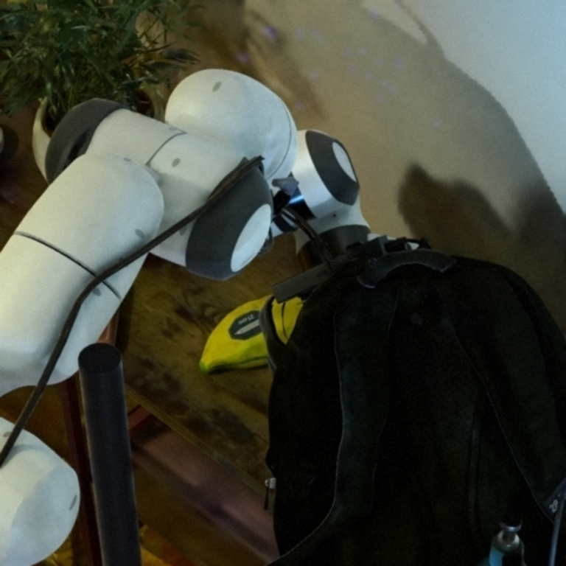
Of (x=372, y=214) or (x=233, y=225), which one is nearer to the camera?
(x=233, y=225)

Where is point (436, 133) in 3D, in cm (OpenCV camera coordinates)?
(17.9, -17.5, 238.4)

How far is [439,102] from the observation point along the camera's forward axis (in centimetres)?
234.7

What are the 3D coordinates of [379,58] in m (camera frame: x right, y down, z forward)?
(0.113, -0.262, 2.382)

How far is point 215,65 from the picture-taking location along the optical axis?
8.657 feet

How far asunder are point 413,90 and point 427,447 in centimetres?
44.4

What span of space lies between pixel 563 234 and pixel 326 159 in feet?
1.015

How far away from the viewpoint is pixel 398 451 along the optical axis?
7.177 ft

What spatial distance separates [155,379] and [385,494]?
1.300 feet

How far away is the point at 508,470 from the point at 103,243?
24.83 inches

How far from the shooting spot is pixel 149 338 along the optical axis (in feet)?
8.233

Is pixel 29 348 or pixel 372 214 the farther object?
pixel 372 214

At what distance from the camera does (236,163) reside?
1.841 metres

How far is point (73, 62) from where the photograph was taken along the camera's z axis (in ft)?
8.204

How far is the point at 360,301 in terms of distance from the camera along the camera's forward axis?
6.950ft

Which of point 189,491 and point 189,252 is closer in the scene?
point 189,252

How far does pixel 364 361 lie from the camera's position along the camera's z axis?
83.71 inches
